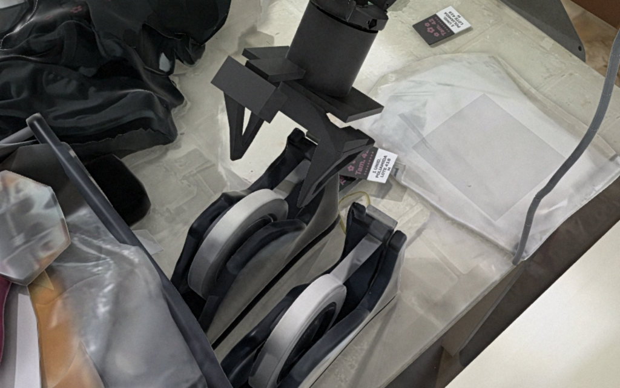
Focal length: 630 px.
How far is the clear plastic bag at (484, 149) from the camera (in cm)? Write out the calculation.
True size ≈ 11.9 cm
Edge pixels: (449, 118), (530, 190)
Size in pixels = √((530 - 449)² + (190 - 118)²) = 108 px
Depth = focal length · true size / size in pixels = 630 · 11.9 / 108 = 69.4 cm
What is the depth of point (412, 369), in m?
1.346
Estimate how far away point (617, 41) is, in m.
0.389
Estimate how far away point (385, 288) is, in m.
0.542
